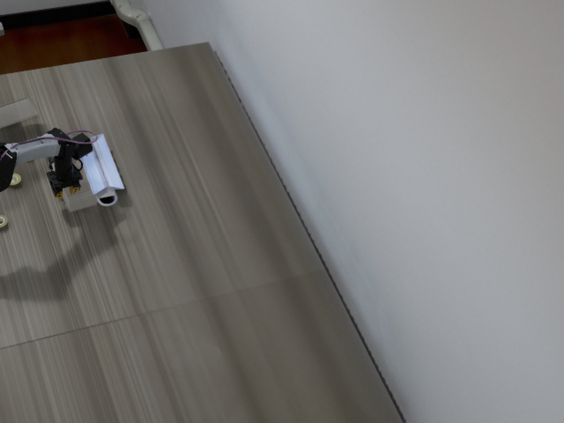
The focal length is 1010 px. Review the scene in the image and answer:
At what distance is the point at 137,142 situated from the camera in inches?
142.80

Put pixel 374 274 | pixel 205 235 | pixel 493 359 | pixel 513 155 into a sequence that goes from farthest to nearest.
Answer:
1. pixel 205 235
2. pixel 374 274
3. pixel 493 359
4. pixel 513 155

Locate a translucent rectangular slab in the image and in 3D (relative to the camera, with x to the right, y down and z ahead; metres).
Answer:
(21,113), at (-0.944, -0.356, 3.652)

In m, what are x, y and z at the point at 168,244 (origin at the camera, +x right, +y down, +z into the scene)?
(-0.374, 0.109, 3.331)

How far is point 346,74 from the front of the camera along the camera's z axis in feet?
9.636

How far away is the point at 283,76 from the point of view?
3420 mm

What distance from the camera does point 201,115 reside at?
3757 mm

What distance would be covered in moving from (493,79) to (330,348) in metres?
1.202

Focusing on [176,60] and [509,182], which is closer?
[509,182]

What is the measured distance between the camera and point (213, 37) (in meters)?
4.057

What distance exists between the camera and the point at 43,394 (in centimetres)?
290.9

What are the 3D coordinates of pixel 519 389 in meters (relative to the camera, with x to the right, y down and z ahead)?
(0.564, 0.424, 2.393)

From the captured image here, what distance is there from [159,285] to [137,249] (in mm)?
161

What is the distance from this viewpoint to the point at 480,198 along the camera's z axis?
7.800 feet

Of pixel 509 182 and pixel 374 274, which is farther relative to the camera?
pixel 374 274

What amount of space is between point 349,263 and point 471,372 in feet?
2.352

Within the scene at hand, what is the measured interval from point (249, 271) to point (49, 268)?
0.640 metres

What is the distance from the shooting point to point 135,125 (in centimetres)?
368.2
